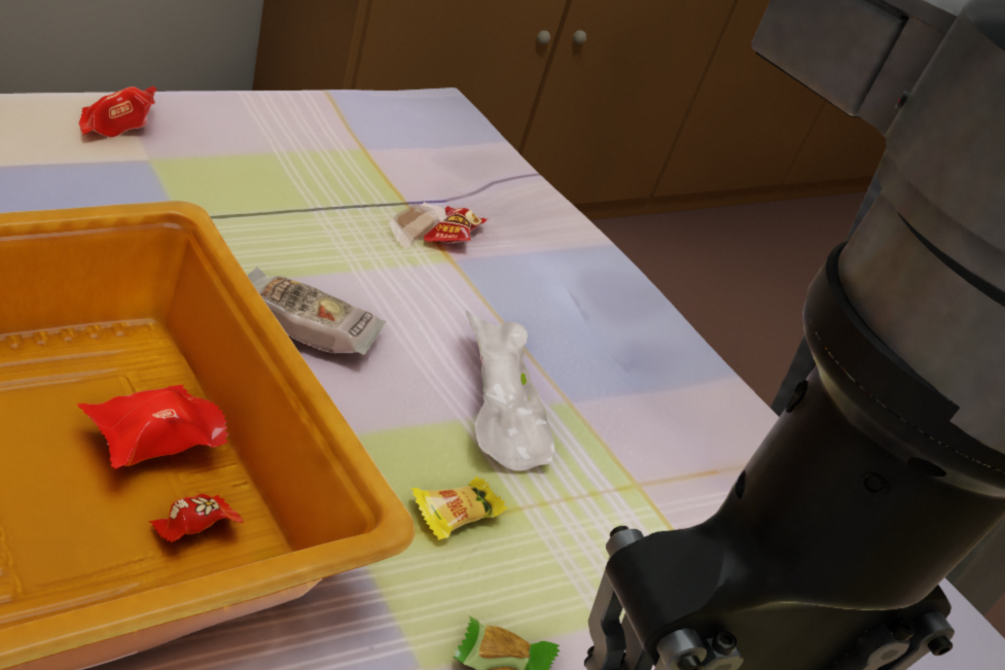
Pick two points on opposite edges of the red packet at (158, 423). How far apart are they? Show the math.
Actual size ≈ 5.8 cm
Opposite edges: (104, 434), (223, 411)
Apparent size = √((223 − 104)² + (434 − 411)²) = 121 px
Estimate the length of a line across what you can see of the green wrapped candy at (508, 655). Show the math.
Actual size ≈ 3.8 cm
Opposite edges: (462, 640), (548, 668)
Apparent size = √((548 − 462)² + (668 − 640)²) = 90 px
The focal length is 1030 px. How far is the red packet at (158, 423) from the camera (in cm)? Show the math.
Distance from the camera = focal length × actual size / apparent size = 1030 × 5.8 / 121 = 49.4 cm
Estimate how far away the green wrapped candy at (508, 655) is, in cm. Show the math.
Distance from the camera = focal length × actual size / apparent size = 1030 × 3.8 / 90 = 43.5 cm
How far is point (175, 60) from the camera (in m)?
2.040
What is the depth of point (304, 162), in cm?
74.5
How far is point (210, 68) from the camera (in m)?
2.084
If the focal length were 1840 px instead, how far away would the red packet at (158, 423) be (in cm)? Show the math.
Distance from the camera = focal length × actual size / apparent size = 1840 × 5.8 / 121 = 88.2 cm
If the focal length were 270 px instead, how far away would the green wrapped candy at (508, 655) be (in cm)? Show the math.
Distance from the camera = focal length × actual size / apparent size = 270 × 3.8 / 90 = 11.4 cm
